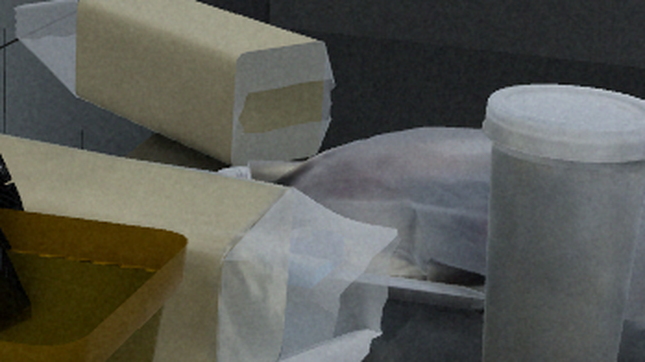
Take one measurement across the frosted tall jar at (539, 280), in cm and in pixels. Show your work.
Physical size ≈ 6.5 cm
Opposite edges: (486, 275), (628, 290)
Apparent size = √((628 − 486)² + (290 − 275)²) = 143 px
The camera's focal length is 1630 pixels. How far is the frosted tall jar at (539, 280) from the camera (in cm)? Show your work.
Depth = focal length × physical size ÷ apparent size = 1630 × 6.5 ÷ 143 = 74.1 cm
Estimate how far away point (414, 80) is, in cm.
141.4
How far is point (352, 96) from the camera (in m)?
1.340
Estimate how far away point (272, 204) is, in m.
0.746
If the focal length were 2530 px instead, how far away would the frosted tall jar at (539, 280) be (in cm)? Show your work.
Depth = focal length × physical size ÷ apparent size = 2530 × 6.5 ÷ 143 = 115.0 cm
